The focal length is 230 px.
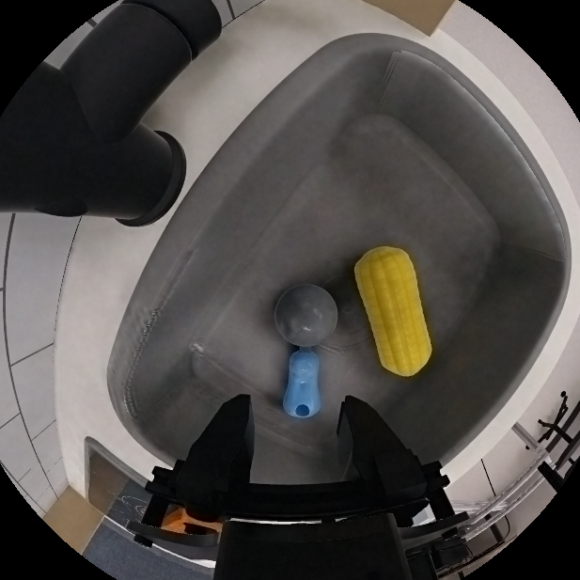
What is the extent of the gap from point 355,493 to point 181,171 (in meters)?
0.117

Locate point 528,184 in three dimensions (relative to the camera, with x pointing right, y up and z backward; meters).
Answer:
(0.116, 0.051, -0.061)

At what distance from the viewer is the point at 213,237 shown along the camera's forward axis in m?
0.075

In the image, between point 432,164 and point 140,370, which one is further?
point 432,164

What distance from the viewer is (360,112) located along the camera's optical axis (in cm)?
10.0

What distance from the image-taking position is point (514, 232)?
9.8 centimetres

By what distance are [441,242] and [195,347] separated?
178 mm

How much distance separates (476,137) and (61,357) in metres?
0.252

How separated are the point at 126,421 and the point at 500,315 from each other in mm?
219

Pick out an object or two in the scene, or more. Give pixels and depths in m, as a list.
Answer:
- yellow corn (403, 315): 0.104 m

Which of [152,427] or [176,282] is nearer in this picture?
[176,282]

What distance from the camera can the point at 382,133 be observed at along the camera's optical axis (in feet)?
0.378

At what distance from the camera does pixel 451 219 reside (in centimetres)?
12.4

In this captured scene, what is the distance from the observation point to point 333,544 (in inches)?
0.74

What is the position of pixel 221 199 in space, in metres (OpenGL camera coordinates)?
(-0.021, 0.027, -0.064)

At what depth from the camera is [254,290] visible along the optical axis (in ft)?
0.451

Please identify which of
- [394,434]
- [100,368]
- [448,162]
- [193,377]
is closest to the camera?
[394,434]

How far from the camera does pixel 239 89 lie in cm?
5.9
